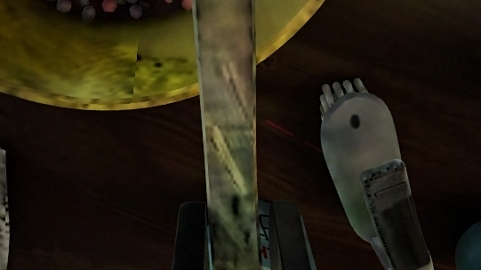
Query: What's the depth of the scrub brush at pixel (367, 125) in this frame? Spell it out.
Result: nineteen centimetres
Query: Before grasping the scrub brush, should you move the gripper right? Return a boolean.
Result: true
